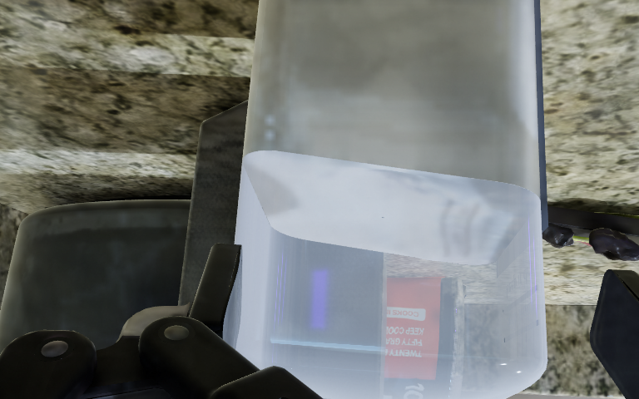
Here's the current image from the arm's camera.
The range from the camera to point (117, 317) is 0.402m.
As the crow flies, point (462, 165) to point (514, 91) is 0.024m.
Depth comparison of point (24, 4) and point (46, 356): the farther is point (24, 4).
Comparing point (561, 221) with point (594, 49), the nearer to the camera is point (594, 49).
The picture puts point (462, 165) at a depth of 0.157m.
